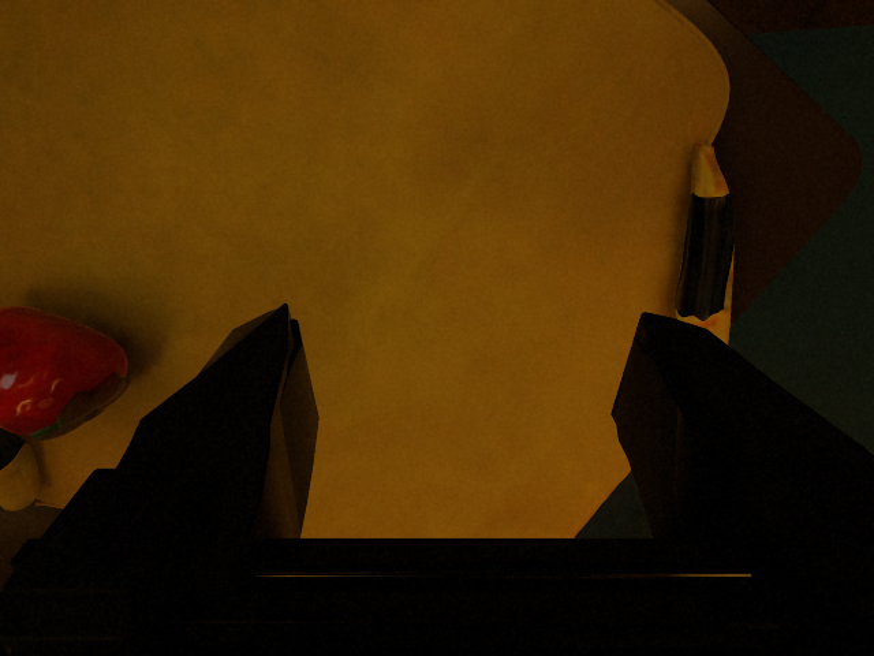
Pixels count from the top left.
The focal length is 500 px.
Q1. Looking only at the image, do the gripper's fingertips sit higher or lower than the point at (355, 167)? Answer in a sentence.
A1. In the image, the gripper's fingertips appear lower than the point at (355, 167).

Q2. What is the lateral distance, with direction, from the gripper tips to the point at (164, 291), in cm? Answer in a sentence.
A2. To line the gripper up with the point at (164, 291), it needs to move 10.7 centimetres to the left.

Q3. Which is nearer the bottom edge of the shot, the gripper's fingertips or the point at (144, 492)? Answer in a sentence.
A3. The point at (144, 492) is closer to the bottom edge than the gripper's fingertips.

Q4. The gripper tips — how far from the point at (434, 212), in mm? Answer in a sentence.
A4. The point at (434, 212) lies roughly 106 millimetres from the fingertips.

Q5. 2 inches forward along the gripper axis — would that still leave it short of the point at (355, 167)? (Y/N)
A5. Y

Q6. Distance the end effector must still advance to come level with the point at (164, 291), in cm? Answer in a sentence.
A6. Moving straight along its axis, the tool tip reaches the level of the point at (164, 291) after 9.2 centimetres.

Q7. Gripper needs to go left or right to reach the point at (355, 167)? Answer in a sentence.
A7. To center on the point at (355, 167), the arm must translate left.

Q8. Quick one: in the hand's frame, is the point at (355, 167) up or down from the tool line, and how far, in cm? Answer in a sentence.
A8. The up/down move of the end effector in its own frame that lines it up with the point at (355, 167) is 1.0 centimetres up.

